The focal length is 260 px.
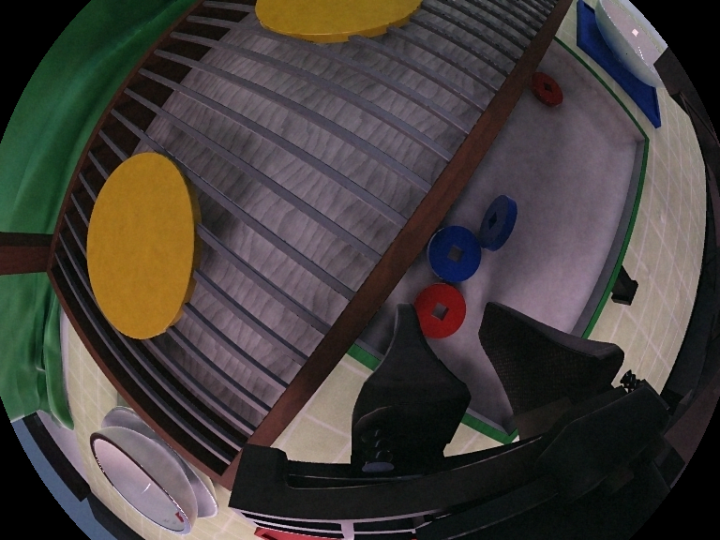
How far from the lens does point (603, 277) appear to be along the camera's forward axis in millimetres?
116

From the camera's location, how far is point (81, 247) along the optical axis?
0.257 feet

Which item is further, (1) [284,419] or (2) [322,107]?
(2) [322,107]

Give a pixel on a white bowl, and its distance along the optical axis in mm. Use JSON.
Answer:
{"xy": [149, 465], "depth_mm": 102}

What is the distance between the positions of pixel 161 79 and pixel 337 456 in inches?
9.67

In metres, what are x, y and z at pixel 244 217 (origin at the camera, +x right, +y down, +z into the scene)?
(-0.036, -0.016, 0.075)

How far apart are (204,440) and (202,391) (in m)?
0.028

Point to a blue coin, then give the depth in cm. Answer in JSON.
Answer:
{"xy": [444, 272], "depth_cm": 13.2}

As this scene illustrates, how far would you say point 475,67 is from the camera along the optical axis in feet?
0.329

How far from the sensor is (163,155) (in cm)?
7.5

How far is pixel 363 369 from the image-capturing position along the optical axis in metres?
0.149

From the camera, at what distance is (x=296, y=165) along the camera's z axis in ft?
0.346

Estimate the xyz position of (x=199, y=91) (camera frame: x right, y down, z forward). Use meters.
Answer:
(-0.091, -0.101, 0.105)

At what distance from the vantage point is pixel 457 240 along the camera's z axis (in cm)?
13.1

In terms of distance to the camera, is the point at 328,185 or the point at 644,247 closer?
the point at 328,185

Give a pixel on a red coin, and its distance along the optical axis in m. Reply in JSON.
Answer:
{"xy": [449, 294], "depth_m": 0.133}

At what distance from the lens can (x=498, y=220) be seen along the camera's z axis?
114 mm

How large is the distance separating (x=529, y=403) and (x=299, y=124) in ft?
0.501

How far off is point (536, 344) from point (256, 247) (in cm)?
12.0
